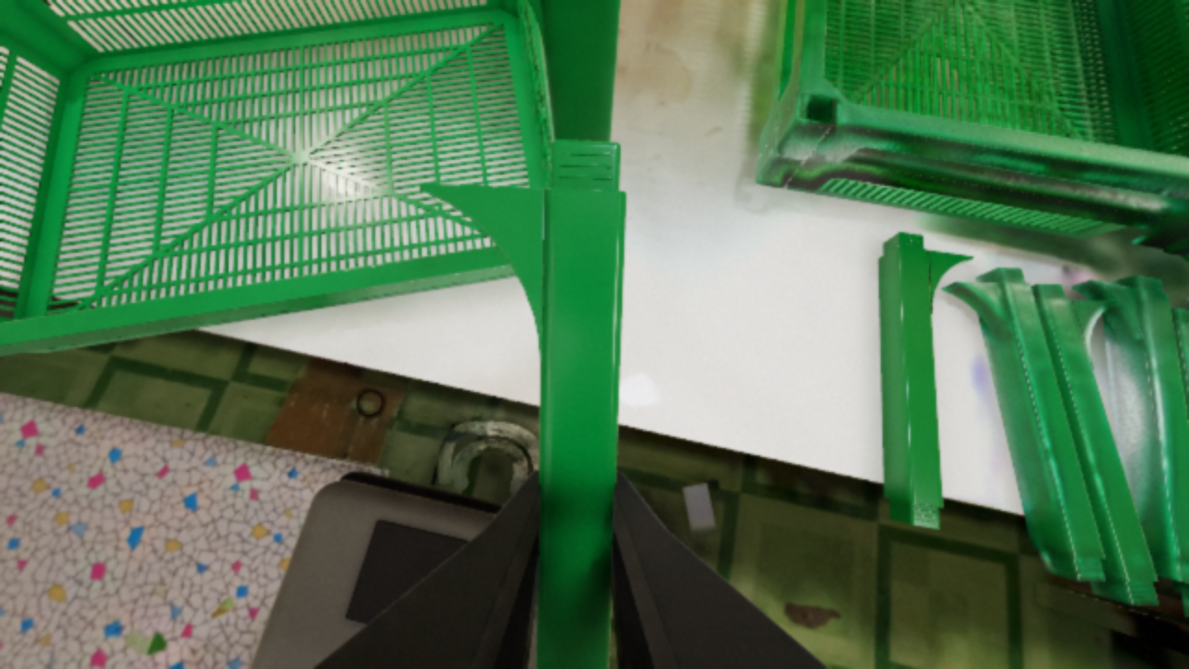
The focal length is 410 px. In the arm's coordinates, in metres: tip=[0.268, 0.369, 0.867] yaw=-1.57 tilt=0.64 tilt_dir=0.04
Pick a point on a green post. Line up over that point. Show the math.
Green post: at (1069, 367)
Going straight down, the gripper lands at: (588, 449)
Error right in the picture ≈ 0.276 m
Error up in the picture ≈ 0.058 m
Picture right, in the arm's axes = (cos(yaw), sin(yaw)) = (cos(-1.57), sin(-1.57)) = (0.001, -1.000)
Picture up, in the arm's axes = (-sin(yaw), cos(yaw)) = (1.000, 0.001)
Move = error right · picture right + error up · picture up = 0.276 · (0.001, -1.000) + 0.058 · (1.000, 0.001) = (0.058, -0.276) m
New position = tip + move = (0.268, 0.369) + (0.058, -0.276) = (0.326, 0.093) m
Distance to move = √(0.058² + (-0.276)²) = 0.282 m
Lined up to begin with (within 0.02 m)? 0.282 ≥ 0.02, so no
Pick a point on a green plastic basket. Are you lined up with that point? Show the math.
Green plastic basket: at (52, 329)
Going straight down, the gripper lands at: (588, 449)
Error right in the picture ≈ -0.256 m
Error up in the picture ≈ 0.062 m
Picture right, in the arm's axes = (cos(yaw), sin(yaw)) = (cos(-1.57), sin(-1.57)) = (0.001, -1.000)
Picture up, in the arm's axes = (-sin(yaw), cos(yaw)) = (1.000, 0.001)
Move = error right · picture right + error up · picture up = -0.256 · (0.001, -1.000) + 0.062 · (1.000, 0.001) = (0.062, 0.256) m
New position = tip + move = (0.268, 0.369) + (0.062, 0.256) = (0.330, 0.625) m
Distance to move = √(0.062² + 0.256²) = 0.263 m
Lined up (within 0.02 m)? 0.263 ≥ 0.02, so no
